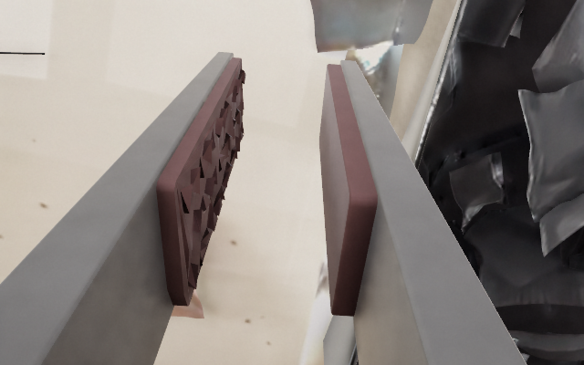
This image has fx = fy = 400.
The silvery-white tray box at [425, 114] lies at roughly 17.5 cm from the camera.
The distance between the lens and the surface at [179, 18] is 21.0 cm.
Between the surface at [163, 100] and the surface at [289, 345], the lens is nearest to the surface at [163, 100].
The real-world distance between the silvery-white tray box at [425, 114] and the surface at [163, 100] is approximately 13.8 cm.
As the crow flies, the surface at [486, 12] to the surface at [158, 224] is 16.9 cm.
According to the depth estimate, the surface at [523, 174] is 21.4 cm from the camera.
